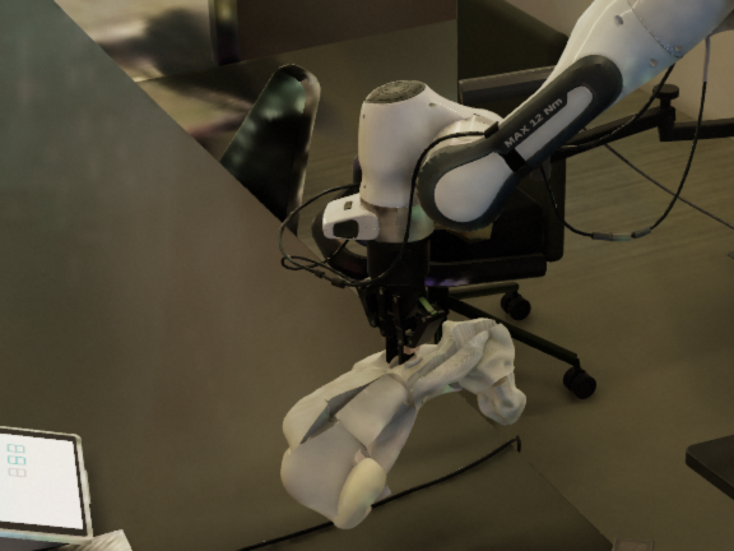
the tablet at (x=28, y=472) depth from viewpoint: 2.4 meters
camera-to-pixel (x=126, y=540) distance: 2.4 meters
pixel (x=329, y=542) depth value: 2.4 meters
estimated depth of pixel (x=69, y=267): 3.1 meters
